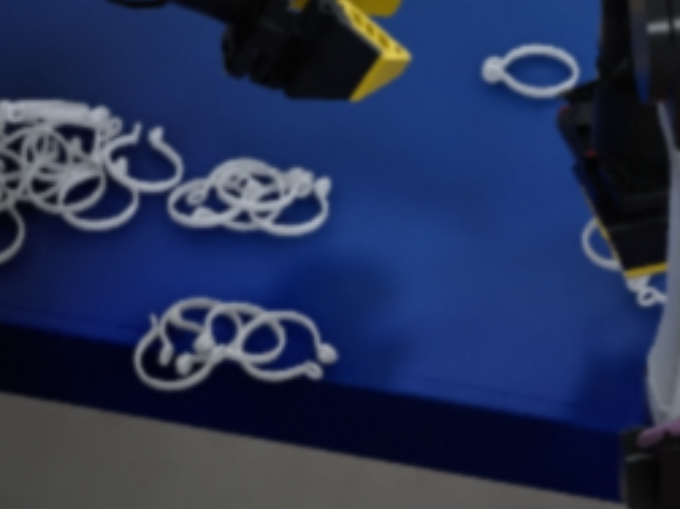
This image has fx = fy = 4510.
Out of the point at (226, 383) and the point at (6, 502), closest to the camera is the point at (226, 383).
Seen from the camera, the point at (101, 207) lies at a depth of 8.5 ft.
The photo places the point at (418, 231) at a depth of 8.4 ft.
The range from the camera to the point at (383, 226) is 8.4 ft.
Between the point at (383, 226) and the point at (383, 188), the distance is 0.1 ft.
